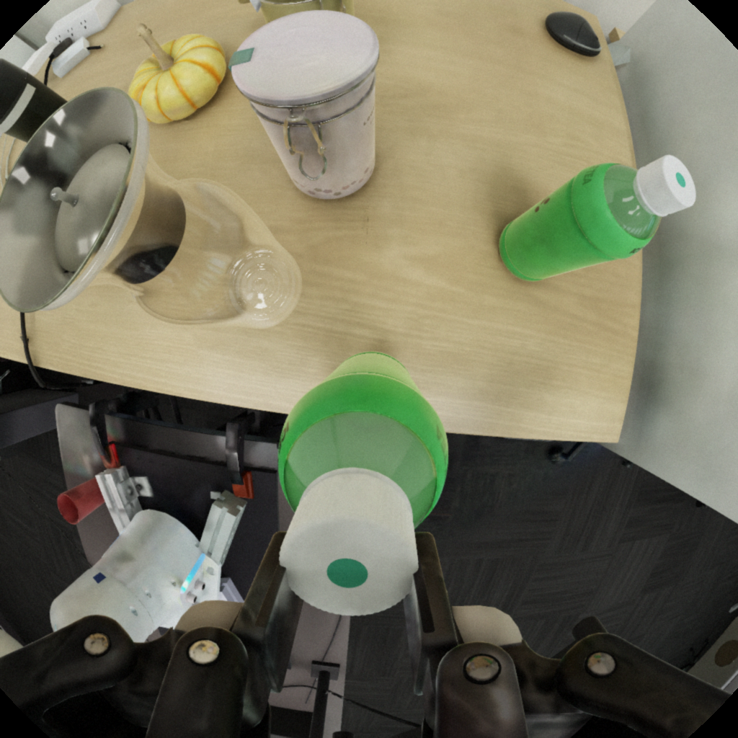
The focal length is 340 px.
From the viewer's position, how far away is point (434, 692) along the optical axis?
0.112 ft

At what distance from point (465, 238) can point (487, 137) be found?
0.131 m

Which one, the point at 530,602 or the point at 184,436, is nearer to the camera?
the point at 184,436

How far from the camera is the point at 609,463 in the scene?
3.855ft

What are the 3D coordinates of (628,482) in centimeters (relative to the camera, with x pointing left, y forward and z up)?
(-122.3, 118.8, -53.4)

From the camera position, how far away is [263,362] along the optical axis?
32.5cm

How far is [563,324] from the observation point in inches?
12.48

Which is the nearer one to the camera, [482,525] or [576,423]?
[576,423]

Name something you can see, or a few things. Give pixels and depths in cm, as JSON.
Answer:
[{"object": "clear carafe", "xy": [206, 261], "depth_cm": 14.1}, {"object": "green bottle", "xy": [620, 228], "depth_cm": 14.6}, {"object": "white canister", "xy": [326, 83], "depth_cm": 13.8}]

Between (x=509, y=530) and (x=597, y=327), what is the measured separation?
1193mm

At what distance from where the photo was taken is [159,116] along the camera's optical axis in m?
0.255

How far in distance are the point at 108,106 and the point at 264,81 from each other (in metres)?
0.108

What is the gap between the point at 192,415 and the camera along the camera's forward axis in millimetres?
1162

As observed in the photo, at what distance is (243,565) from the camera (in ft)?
1.443

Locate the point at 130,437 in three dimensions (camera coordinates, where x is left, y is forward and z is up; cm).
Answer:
(37.8, 43.3, -10.9)

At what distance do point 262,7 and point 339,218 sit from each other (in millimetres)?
236

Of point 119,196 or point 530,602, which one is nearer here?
point 119,196

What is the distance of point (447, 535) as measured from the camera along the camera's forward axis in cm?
121.1
